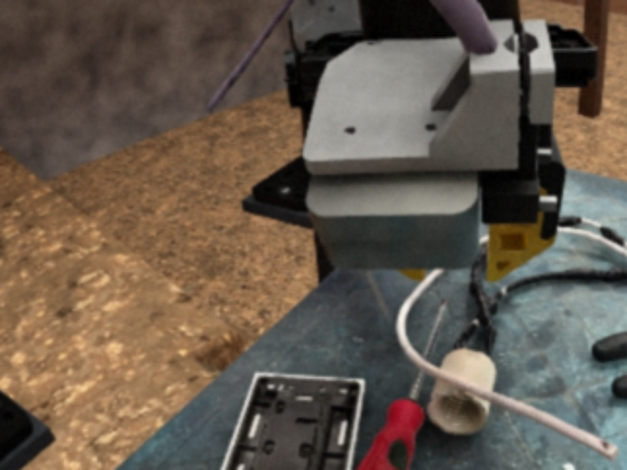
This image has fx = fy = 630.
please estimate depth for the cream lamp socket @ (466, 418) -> approx. 0.351 m
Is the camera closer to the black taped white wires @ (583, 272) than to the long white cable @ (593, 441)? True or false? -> false
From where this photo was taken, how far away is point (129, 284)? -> approx. 1.307 m
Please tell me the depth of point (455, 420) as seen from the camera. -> approx. 0.351 m
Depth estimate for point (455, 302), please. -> approx. 0.457 m
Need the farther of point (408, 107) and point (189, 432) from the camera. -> point (189, 432)
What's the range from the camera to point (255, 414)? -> approx. 0.372 m
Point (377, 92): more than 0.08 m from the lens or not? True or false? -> true
